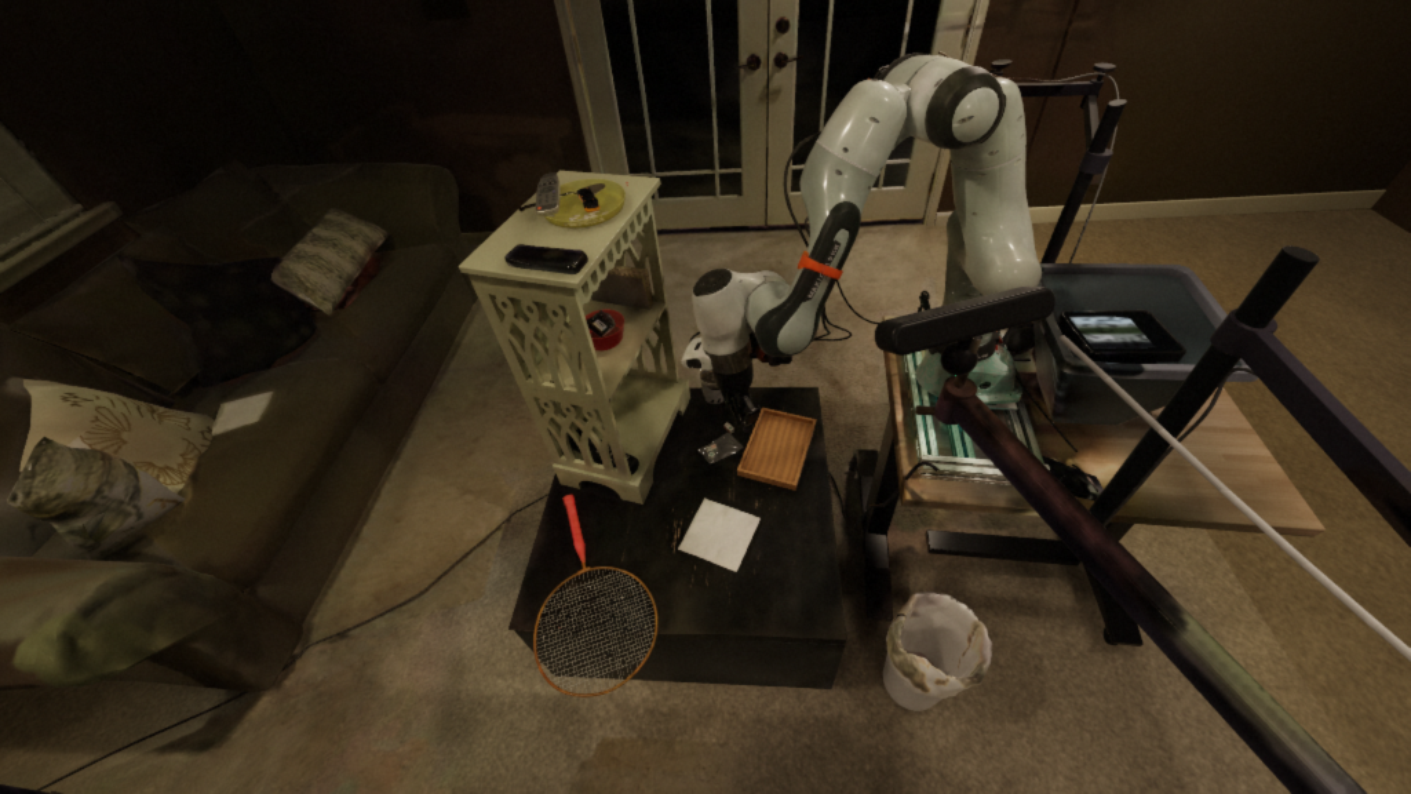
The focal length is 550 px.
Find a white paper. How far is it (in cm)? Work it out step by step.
Position in the image: (718, 536)
Edge pixels: (691, 522), (747, 545)
Apparent size = sqrt((747 - 691)^2 + (545 - 522)^2) = 61 px
Real size ≈ 16.1 cm
Distance = focal length * real size / apparent size = 550 * 16.1 / 61 = 145.2 cm
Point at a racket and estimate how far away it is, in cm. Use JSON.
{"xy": [572, 509], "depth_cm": 148.9}
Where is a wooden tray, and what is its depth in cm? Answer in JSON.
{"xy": [765, 455], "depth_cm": 159.2}
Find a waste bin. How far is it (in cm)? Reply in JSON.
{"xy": [948, 660], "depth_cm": 142.9}
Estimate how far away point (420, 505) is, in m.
2.032
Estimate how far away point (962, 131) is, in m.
0.750
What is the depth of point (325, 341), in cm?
212.7
